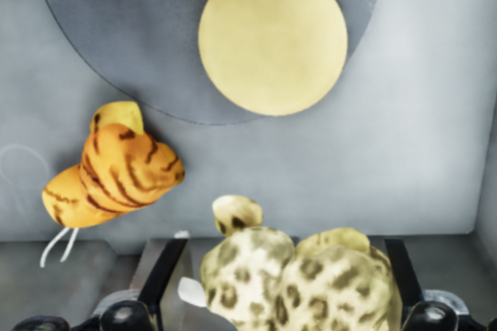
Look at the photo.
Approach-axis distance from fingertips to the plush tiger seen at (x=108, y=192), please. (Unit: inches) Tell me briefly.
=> Looks like 2.3 inches.
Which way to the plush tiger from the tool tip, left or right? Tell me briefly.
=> The answer is left.
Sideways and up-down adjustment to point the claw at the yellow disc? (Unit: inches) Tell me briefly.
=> Adjust 0.6 inches to the left and 3.0 inches up.
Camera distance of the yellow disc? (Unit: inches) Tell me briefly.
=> About 8.9 inches.
